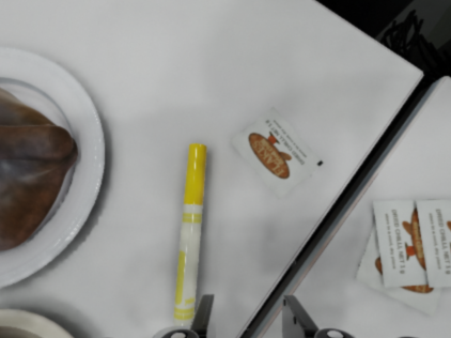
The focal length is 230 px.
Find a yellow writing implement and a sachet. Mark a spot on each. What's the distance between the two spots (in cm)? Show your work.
Yellow writing implement: pixel (184, 278), depth ≈ 16.2 cm
Sachet: pixel (394, 216), depth ≈ 17.8 cm
Gap in the image plane ≈ 16.3 cm
Depth gap = 17.8 − 16.2 = 1.6 cm
Total distance = √(gap in the image plane² + depth gap²) = √(16.3² + 1.6²) = 16.4 cm
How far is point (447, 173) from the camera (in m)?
0.187
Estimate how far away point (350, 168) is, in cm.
18.7
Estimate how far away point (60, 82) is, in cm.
18.3
